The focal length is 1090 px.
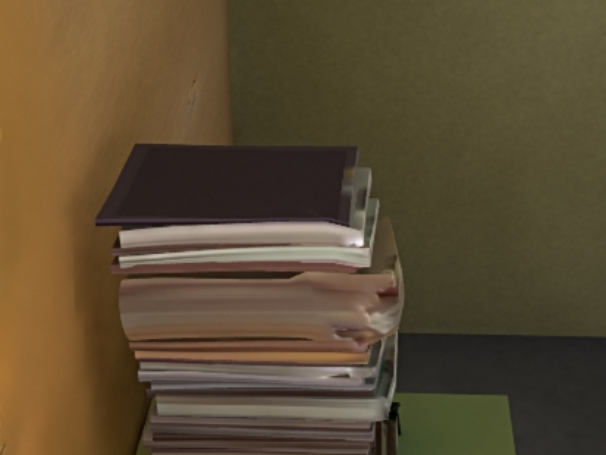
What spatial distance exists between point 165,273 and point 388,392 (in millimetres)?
328

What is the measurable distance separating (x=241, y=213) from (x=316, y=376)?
24.3 cm

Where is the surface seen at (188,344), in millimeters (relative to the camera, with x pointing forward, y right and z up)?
(1386, -147, -150)

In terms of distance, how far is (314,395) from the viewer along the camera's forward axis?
1411 mm

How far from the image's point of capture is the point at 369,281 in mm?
1318

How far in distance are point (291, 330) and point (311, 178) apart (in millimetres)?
195

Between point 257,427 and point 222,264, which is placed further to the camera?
point 257,427

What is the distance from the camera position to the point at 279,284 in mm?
1329

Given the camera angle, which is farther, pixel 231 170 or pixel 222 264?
pixel 231 170

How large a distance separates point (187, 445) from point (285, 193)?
384 millimetres

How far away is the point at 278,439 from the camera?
145.2 centimetres

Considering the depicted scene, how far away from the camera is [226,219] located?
1289 millimetres

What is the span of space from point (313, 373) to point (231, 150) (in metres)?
0.320

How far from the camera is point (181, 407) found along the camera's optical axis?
56.62 inches

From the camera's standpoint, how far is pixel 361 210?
132.8 cm

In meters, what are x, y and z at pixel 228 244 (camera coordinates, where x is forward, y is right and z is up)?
(1.306, -0.090, -0.021)

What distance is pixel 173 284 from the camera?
1343 mm

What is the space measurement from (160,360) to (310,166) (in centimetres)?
31.7

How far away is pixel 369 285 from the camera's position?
132.1 cm

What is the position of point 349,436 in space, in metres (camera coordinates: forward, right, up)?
(1.440, 0.062, -0.278)
